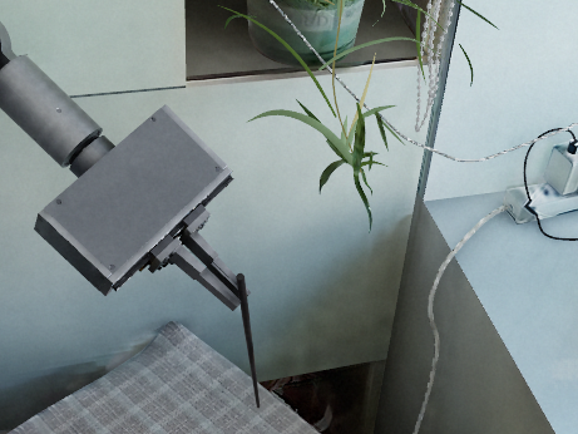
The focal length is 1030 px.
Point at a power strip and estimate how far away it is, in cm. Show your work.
Pixel: (574, 181)
Endpoints: (550, 154), (564, 214)
Apparent span = sqrt((564 - 550)^2 + (214 - 154)^2) = 62 px
Real span: about 8.4 cm
Depth = focal length * real span / apparent span = 1030 * 8.4 / 62 = 139.5 cm
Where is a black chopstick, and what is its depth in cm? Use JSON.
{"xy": [245, 301], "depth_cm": 89.8}
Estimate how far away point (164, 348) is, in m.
1.372
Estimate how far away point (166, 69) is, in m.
1.117
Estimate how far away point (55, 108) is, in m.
0.857
